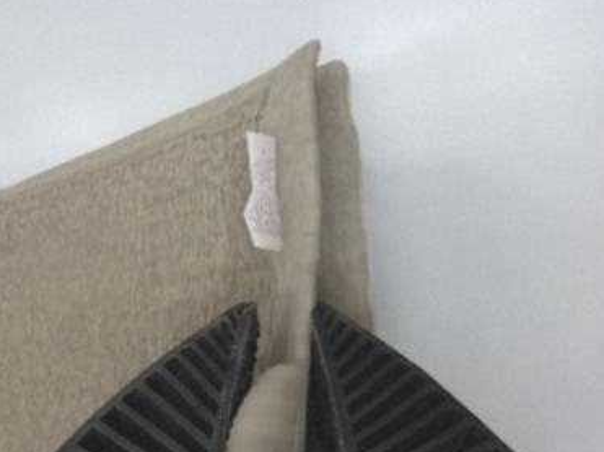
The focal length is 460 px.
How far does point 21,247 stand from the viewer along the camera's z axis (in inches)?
7.40

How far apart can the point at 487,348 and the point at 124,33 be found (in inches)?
8.83

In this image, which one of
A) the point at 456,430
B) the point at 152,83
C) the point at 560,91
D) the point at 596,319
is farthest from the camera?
the point at 152,83

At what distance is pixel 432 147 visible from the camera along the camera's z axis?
171 mm

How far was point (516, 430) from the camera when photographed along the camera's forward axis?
0.139 meters

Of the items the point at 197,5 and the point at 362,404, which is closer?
the point at 362,404

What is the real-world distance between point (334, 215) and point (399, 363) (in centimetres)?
5.4

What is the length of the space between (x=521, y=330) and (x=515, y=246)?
1.06 inches

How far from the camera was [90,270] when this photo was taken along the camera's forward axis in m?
0.164

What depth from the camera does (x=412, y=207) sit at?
16.7cm

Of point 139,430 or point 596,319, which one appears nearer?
point 139,430

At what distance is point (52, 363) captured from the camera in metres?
0.159

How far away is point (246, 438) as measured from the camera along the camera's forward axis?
69 mm

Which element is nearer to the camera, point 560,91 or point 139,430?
point 139,430

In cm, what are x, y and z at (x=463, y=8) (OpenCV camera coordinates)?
(6.3, -8.5, 18.4)

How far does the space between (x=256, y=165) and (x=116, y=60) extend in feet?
0.515

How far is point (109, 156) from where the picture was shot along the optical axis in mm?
179

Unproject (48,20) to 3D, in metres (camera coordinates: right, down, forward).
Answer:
(-0.146, -0.119, 0.262)

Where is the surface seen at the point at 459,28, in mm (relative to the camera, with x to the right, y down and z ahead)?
(61, -76, 182)

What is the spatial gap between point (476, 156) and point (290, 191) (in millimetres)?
80

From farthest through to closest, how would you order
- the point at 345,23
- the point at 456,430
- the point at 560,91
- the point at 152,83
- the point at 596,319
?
the point at 152,83, the point at 345,23, the point at 560,91, the point at 596,319, the point at 456,430

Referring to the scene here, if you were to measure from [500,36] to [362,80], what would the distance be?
0.052 meters

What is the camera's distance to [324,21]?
0.202 m
